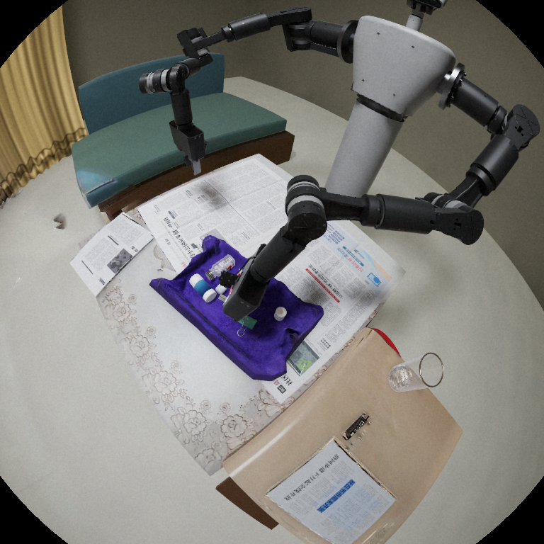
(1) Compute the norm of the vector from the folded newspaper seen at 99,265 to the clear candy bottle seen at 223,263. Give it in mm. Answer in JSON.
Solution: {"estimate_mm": 412}
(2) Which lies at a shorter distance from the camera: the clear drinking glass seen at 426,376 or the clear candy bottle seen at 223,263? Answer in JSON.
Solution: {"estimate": "clear drinking glass"}
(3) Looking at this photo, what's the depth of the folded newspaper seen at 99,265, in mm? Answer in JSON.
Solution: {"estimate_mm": 600}
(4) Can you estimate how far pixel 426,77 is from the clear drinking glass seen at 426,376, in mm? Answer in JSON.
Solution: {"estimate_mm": 775}
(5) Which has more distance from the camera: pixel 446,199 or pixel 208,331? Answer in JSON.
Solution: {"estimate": "pixel 208,331"}
